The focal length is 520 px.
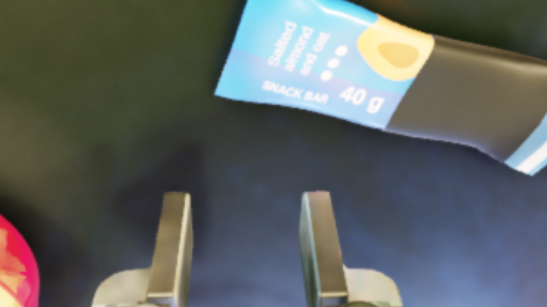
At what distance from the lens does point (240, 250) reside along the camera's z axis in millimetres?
277

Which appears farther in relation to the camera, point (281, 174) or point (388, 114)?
point (281, 174)

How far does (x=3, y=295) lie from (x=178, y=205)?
0.147m

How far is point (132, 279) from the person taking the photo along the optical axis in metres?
0.119

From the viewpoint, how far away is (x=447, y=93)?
20.7 centimetres

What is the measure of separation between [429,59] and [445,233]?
0.119 m

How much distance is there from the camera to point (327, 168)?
246 millimetres

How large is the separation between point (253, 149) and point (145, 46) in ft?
0.220

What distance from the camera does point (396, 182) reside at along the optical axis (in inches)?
10.05

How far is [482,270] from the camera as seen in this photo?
0.997ft

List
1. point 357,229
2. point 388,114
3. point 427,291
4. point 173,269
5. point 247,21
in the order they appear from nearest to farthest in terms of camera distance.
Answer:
point 173,269 < point 247,21 < point 388,114 < point 357,229 < point 427,291

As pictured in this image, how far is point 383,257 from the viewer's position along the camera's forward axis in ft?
0.951

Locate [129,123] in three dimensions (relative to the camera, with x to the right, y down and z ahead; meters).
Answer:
(-0.062, -0.013, 0.220)

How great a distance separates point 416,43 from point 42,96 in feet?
0.480

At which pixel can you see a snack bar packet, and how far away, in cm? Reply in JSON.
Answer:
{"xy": [478, 101], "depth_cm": 21.2}

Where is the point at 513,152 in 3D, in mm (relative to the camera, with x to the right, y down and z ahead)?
(99, 0, 228)

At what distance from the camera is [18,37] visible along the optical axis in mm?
191

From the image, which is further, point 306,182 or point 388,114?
point 306,182
